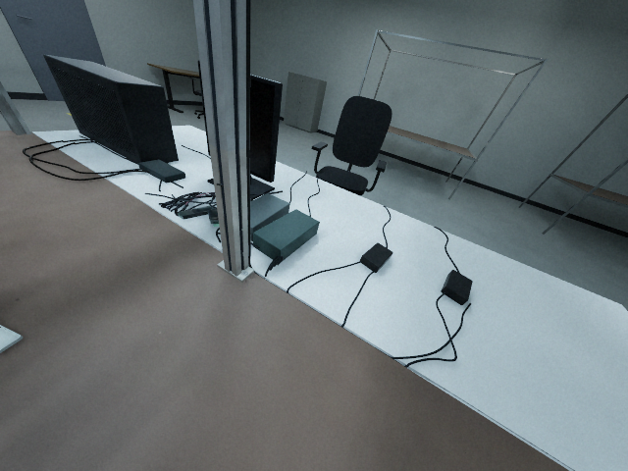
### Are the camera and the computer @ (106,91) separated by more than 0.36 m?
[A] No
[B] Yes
[B] Yes

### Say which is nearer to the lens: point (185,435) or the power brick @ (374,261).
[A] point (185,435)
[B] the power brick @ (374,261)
[A] point (185,435)

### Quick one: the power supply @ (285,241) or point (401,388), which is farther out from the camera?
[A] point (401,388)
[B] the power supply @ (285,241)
[B] the power supply @ (285,241)

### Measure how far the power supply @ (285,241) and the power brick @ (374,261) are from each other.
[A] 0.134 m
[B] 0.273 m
[B] 0.273 m

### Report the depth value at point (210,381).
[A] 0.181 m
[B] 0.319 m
[B] 0.319 m

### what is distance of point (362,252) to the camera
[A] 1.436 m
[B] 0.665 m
[B] 0.665 m

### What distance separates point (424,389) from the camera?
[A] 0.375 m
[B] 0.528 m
[A] 0.375 m

